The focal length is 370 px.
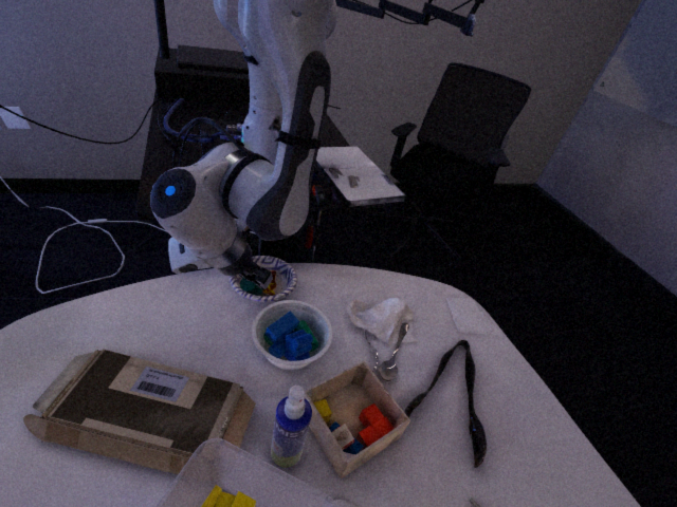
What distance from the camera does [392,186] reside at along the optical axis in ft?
3.34

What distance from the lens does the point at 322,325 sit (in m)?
0.76

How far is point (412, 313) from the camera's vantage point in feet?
2.91

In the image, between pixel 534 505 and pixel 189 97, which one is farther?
pixel 189 97

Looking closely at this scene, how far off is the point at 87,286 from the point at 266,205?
5.298ft

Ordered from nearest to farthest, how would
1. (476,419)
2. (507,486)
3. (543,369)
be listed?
(507,486)
(476,419)
(543,369)

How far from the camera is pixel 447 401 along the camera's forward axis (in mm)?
729

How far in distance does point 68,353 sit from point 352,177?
73.0cm

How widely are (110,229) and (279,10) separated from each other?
6.519 feet

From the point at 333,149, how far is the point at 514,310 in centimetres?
153.2

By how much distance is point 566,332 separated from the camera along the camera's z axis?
2036mm

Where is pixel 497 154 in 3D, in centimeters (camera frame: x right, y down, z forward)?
(82.5, -51.2, 192.8)

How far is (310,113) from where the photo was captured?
0.47 m

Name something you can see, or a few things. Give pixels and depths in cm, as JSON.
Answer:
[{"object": "napkin", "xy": [472, 322], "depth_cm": 89.9}, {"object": "chair", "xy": [442, 165], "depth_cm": 227.1}, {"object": "open cardboard box", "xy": [150, 423], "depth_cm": 56.2}, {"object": "blue clover block", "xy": [293, 340], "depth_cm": 69.6}, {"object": "spray bottle", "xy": [291, 431], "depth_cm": 50.3}]

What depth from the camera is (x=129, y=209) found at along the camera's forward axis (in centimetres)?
217.9

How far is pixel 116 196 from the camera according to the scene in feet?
7.38

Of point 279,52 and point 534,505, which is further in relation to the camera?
point 534,505

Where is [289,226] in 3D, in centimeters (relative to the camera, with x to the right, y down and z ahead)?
(-7.0, -3.9, 53.2)
